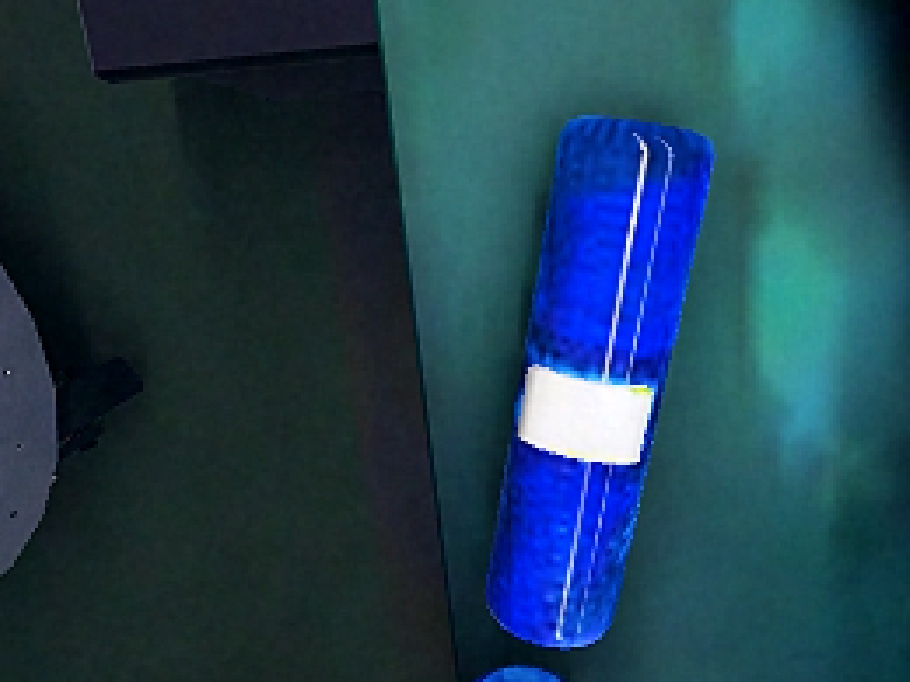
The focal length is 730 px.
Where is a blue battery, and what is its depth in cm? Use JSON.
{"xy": [596, 299], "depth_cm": 7.9}
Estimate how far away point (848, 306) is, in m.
0.10
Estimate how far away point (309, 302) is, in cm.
85.5
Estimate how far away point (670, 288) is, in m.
0.08
